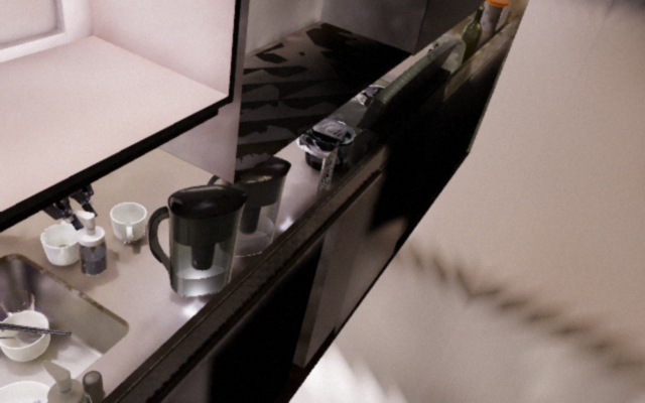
Any idea how far the pitcher seen at (216, 241) is from the soap dispenser seen at (95, 266), in centimeters? Answer: 31 centimetres
Any idea how far pixel (51, 248) is from the white mug seen at (127, 226), in centimeters? Answer: 18 centimetres
Any idea how far pixel (325, 88) is from pixel (443, 87), in centimeters? Answer: 114 centimetres
Any idea how far pixel (316, 79) is from pixel (257, 346), in centimeters? Answer: 79 centimetres
Any idea how far pixel (66, 158) is from pixel (370, 1), in centimeters? Answer: 120 centimetres
